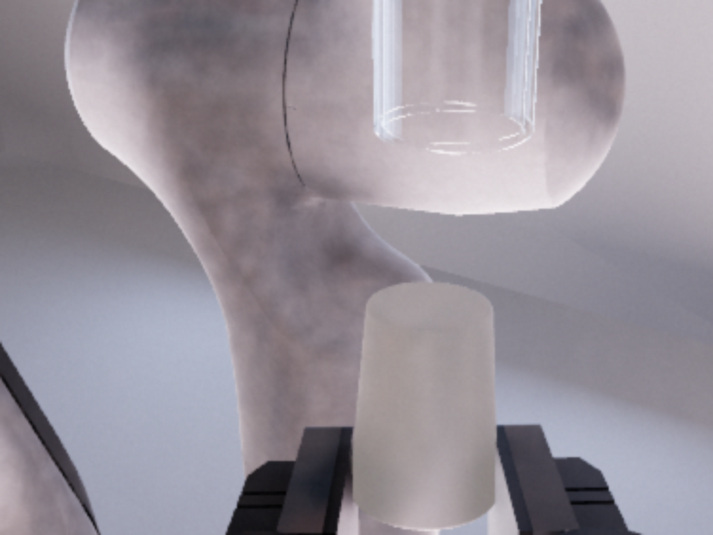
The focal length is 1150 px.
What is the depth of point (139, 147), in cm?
51.3
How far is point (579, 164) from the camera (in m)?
0.468
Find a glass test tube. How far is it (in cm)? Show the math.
Location: (423, 73)
Endpoints: (373, 32), (538, 32)
Apparent span = 538 - 373 = 165 px
Real span ≈ 1.8 cm
Distance from the camera = focal length * real span / apparent span = 1150 * 1.8 / 165 = 12.5 cm
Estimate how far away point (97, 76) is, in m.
0.503
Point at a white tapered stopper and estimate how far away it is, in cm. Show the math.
Location: (421, 444)
Endpoints: (424, 282), (424, 531)
Apparent span = 531 - 282 = 249 px
Real span ≈ 3.2 cm
Distance from the camera = focal length * real span / apparent span = 1150 * 3.2 / 249 = 14.8 cm
